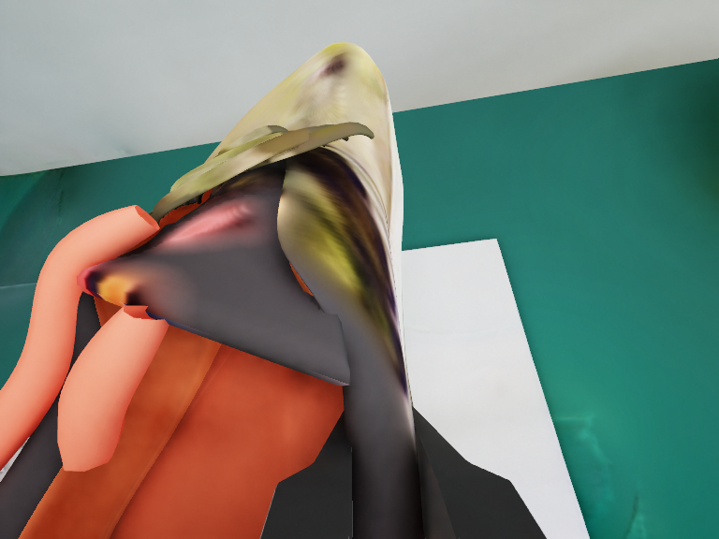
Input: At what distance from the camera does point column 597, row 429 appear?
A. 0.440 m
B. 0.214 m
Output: B.
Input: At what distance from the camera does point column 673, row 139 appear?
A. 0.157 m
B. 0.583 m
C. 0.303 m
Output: C.
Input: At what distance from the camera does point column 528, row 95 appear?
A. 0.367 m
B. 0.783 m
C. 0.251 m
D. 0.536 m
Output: A.
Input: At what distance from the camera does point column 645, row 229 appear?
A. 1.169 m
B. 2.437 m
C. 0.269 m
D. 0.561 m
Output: C.
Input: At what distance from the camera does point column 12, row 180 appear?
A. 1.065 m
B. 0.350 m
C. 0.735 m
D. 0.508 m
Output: D.
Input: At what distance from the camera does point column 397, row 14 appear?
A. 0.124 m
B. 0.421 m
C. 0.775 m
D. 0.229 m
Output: B.
